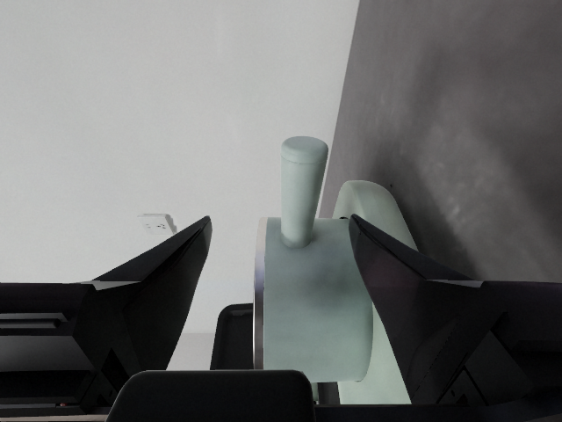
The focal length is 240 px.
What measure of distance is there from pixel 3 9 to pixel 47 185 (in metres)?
0.395

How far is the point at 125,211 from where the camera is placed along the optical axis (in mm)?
705

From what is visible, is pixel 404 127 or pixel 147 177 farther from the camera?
pixel 147 177

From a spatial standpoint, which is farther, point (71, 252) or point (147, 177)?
point (71, 252)

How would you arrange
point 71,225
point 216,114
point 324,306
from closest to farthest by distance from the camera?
point 324,306 < point 216,114 < point 71,225

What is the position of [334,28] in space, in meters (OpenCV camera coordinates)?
(0.088, -0.303, 0.401)

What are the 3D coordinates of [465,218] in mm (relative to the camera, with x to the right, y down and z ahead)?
(124, 5, 161)

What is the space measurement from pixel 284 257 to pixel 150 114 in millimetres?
477

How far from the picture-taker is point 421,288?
0.247ft

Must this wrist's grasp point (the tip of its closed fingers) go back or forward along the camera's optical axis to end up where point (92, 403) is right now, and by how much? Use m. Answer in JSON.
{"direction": "back", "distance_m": 0.074}

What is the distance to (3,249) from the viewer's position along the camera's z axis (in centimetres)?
83.1

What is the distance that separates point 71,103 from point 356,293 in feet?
2.065

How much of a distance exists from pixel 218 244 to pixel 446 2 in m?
0.777

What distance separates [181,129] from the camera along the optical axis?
0.525 m

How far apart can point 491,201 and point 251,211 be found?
23.84 inches

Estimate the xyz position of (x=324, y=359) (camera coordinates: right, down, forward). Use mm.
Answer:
(33, 111, 180)

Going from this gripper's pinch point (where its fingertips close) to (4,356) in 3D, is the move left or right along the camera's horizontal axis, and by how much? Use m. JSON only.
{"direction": "left", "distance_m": 0.059}

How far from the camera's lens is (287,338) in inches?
6.89

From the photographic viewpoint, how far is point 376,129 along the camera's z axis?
1.007ft

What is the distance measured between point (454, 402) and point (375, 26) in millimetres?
388

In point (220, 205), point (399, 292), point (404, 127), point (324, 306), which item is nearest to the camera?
point (399, 292)

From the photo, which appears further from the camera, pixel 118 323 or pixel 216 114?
pixel 216 114

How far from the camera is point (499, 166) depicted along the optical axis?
13.7 centimetres

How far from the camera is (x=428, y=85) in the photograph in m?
0.202

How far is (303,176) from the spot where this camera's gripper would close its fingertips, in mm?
44

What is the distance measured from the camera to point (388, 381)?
0.498ft

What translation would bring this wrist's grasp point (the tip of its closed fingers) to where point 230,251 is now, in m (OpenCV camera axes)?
(-0.178, 0.132, 0.721)
